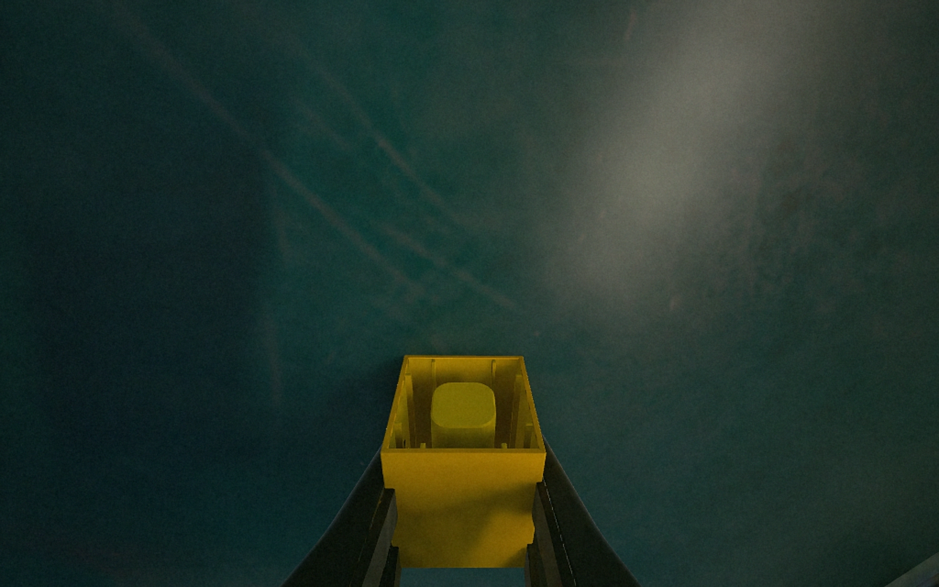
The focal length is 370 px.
Operator: How much jaw opening does the yellow toy brick require? Round it. Use a full sentence.
Robot: From the image, the width of the yellow toy brick is estimated at 3 cm.
Operator: Looking at this photo, what's the depth of the yellow toy brick? Round it. Use a full sentence.
Robot: Looking through the camera, the yellow toy brick is about 8 cm away.
